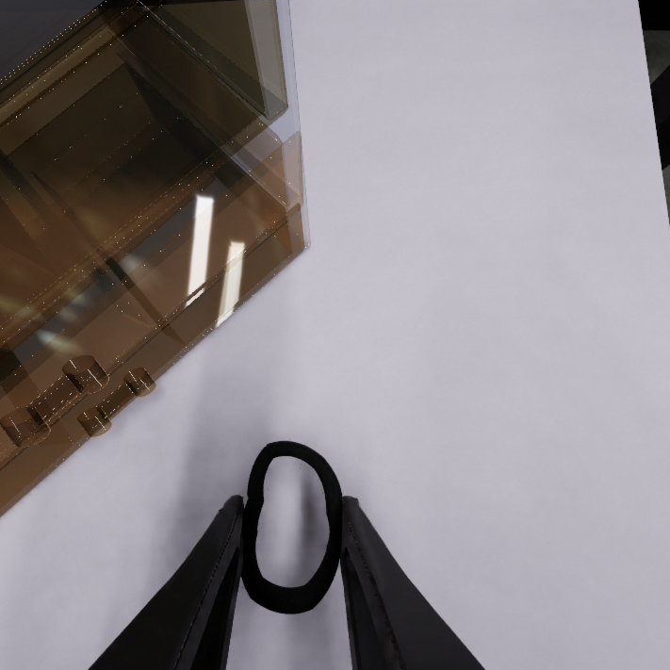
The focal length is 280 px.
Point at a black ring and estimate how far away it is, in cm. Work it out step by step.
Location: (253, 574)
Endpoints: (290, 614), (293, 442)
Apparent size = √((293 − 290)² + (614 − 442)²) = 172 px
Actual size ≈ 5.3 cm
Distance from the camera = focal length × actual size ÷ apparent size = 280 × 5.3 ÷ 172 = 8.6 cm
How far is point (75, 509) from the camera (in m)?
0.136
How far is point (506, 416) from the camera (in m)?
0.126
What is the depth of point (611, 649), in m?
0.109
